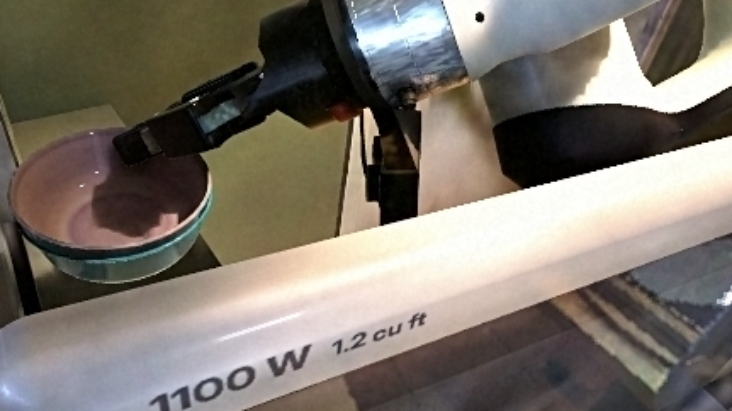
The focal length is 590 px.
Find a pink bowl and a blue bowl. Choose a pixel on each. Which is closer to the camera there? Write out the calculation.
Pink bowl: at (126, 214), depth ≈ 38.7 cm
Blue bowl: at (174, 253), depth ≈ 35.0 cm
Compare the depths: 35.0 < 38.7
Closer: blue bowl
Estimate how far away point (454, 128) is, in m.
1.251
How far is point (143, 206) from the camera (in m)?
0.395
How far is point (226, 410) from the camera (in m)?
0.162
